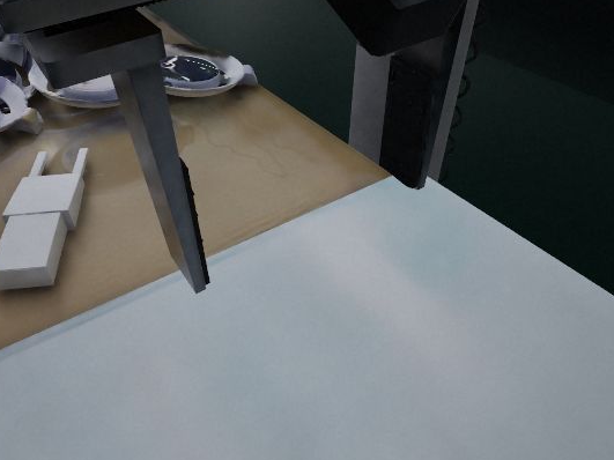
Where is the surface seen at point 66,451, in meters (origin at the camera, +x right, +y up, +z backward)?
(-0.125, -0.116, -0.262)

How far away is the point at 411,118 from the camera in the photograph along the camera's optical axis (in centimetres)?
20.8

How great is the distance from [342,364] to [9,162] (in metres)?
0.399

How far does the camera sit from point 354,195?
432mm

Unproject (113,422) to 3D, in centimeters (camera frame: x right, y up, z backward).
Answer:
(-10.5, -10.5, -27.5)

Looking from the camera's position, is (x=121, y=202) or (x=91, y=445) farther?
(x=121, y=202)

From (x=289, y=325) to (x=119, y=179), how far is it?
0.249m

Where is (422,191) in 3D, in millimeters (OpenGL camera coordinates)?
(94, 32, -438)

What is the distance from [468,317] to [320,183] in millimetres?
194

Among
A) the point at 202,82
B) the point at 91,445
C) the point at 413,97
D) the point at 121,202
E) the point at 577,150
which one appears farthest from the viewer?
the point at 577,150

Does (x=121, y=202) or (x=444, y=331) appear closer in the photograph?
(x=444, y=331)

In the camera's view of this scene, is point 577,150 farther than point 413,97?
Yes

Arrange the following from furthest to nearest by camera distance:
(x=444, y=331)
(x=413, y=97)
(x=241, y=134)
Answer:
(x=241, y=134) → (x=444, y=331) → (x=413, y=97)

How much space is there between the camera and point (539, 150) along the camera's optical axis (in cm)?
194.2

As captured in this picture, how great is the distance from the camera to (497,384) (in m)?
0.302

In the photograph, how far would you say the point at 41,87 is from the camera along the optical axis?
0.557 metres

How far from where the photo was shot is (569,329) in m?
0.333

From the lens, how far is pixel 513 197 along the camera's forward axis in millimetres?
1732

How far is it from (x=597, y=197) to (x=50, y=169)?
67.28 inches

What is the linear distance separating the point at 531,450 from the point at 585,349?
0.081 m

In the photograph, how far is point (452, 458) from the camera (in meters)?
0.268

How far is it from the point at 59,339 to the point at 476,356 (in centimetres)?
25.5

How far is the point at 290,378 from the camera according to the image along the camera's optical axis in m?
0.300
